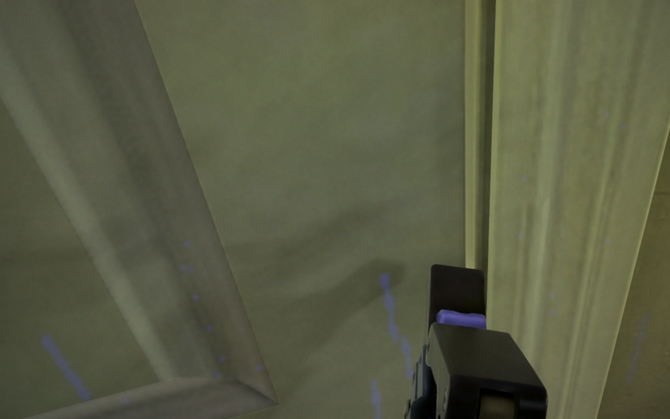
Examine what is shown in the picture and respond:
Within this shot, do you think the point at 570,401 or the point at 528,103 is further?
the point at 570,401

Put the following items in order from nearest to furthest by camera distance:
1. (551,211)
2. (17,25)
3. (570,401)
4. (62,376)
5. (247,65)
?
(17,25)
(247,65)
(551,211)
(62,376)
(570,401)

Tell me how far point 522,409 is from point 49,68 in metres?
0.174

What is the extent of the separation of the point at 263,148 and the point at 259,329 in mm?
109

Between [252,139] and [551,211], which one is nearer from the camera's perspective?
[252,139]

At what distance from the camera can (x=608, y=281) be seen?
0.368 metres

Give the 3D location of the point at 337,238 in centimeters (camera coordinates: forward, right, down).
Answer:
(33.0, 0.1, 1.2)

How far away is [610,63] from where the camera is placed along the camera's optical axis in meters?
0.274

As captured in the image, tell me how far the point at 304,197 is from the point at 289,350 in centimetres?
10.2

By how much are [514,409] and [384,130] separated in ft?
0.376

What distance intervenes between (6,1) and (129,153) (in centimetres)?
7.1

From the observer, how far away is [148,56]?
249 millimetres

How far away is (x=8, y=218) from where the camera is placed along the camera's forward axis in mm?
282

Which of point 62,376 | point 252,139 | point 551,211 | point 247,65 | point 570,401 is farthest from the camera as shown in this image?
point 570,401

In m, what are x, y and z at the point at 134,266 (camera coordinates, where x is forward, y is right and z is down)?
(0.324, -0.080, 0.023)

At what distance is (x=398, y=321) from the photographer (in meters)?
0.385

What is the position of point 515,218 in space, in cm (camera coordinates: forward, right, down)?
(33.3, 7.5, 0.4)

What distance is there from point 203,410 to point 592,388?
21.1 cm

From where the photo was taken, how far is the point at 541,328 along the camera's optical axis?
1.313ft

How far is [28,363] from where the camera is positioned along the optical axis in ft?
1.125

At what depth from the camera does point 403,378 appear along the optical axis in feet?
1.393

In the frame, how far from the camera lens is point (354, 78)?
0.894ft

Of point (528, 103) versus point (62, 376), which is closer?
point (528, 103)
